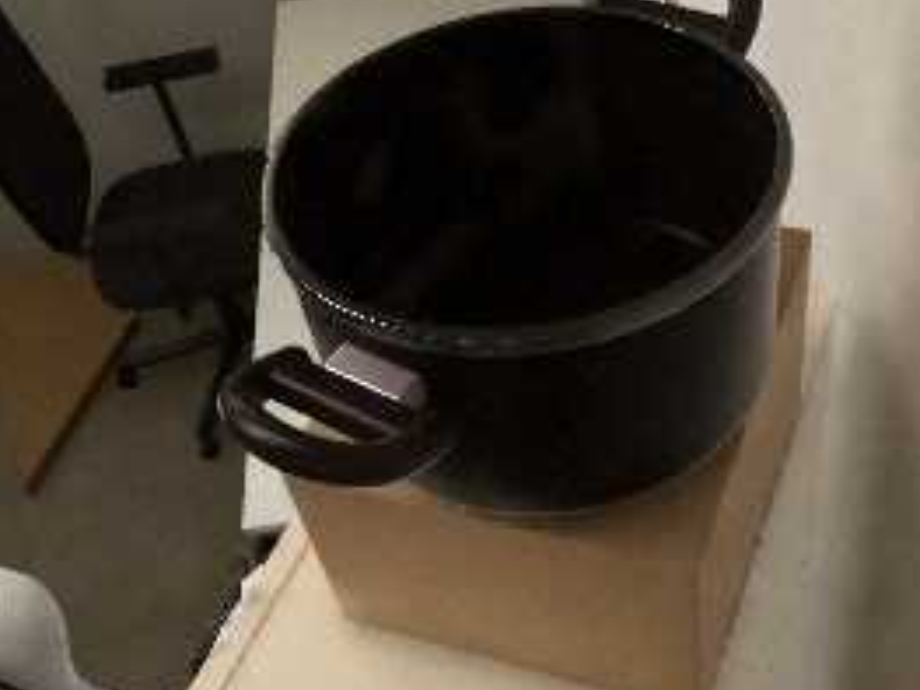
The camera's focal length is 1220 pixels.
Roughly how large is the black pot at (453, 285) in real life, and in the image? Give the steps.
Real size ≈ 24.4 cm
Opposite edges: (262, 185), (779, 249)
Apparent size = sqrt((779 - 262)^2 + (249 - 185)^2) = 521 px
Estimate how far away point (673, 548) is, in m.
0.583
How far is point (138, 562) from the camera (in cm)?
275.6
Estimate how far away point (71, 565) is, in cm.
277.0
